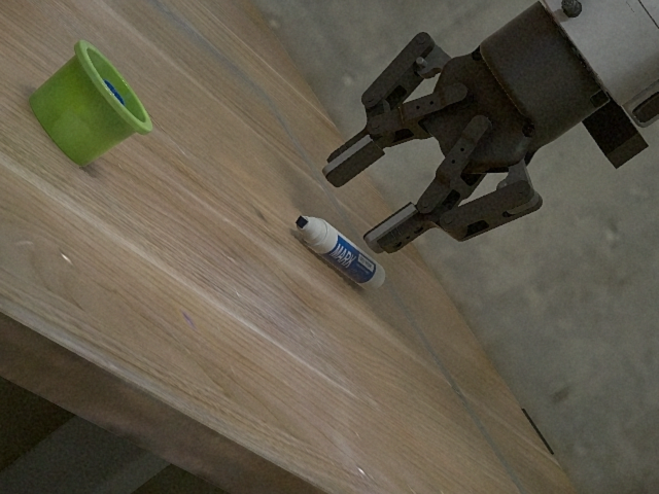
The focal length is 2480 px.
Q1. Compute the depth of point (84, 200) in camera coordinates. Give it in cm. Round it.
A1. 108 cm.

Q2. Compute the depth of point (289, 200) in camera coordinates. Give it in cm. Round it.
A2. 156 cm.

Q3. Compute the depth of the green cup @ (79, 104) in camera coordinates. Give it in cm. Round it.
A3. 109 cm.

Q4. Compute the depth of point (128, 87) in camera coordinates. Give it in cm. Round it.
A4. 113 cm.

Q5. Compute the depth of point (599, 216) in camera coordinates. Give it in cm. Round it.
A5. 189 cm.

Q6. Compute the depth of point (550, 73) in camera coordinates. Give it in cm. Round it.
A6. 148 cm.

